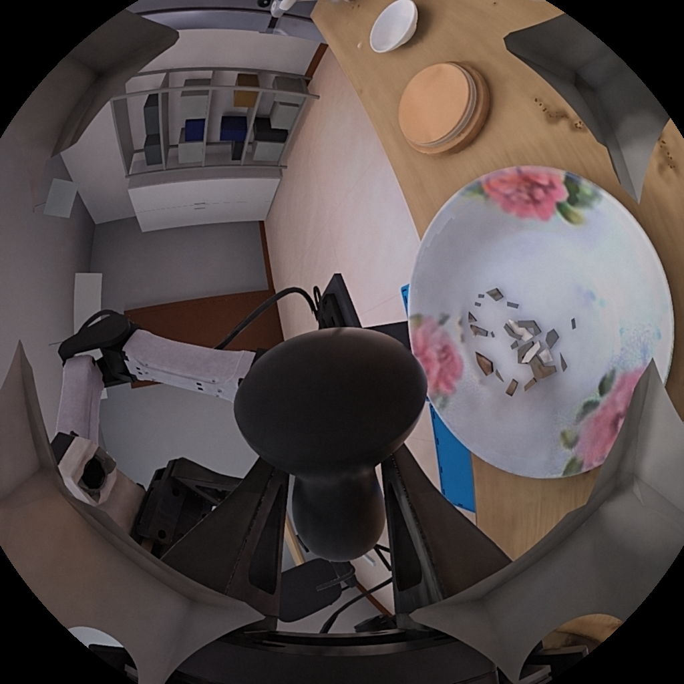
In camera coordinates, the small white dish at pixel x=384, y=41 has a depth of 18.6 cm.
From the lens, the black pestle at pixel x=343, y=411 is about 5.2 cm away.
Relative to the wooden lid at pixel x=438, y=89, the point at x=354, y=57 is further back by 10.0 cm.
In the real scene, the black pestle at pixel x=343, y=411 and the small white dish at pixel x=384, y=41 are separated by 40.8 cm, point to point.
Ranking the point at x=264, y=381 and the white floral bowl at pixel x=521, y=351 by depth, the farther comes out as the white floral bowl at pixel x=521, y=351.
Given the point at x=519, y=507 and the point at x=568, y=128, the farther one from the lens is the point at x=519, y=507.
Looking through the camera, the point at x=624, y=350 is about 9.4 cm away.
